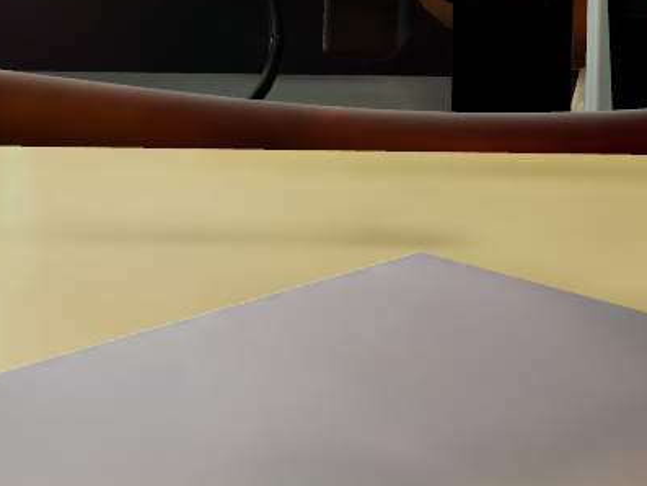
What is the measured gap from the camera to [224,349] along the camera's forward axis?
479 millimetres

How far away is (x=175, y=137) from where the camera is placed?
0.739 m

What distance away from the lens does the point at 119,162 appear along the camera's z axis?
0.651 meters

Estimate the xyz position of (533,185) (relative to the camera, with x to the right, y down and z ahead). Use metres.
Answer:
(0.044, -0.012, 0.634)

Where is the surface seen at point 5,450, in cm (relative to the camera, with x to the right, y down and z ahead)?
(-4.5, 2.9, 42.4)

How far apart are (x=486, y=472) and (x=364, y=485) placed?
0.018 m

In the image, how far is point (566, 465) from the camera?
421mm

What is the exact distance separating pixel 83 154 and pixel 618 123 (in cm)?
13.9

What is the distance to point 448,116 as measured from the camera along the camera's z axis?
735 millimetres

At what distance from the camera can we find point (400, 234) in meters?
0.587

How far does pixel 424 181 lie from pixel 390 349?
0.519ft

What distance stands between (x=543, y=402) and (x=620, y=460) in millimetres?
31

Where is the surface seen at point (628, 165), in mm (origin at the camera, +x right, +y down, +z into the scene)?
(66, -17, 656)

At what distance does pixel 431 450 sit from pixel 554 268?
0.139 meters

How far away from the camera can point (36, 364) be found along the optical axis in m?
0.469

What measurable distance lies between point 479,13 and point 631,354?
78.4cm

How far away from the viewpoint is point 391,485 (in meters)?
0.411

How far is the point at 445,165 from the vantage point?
2.142ft
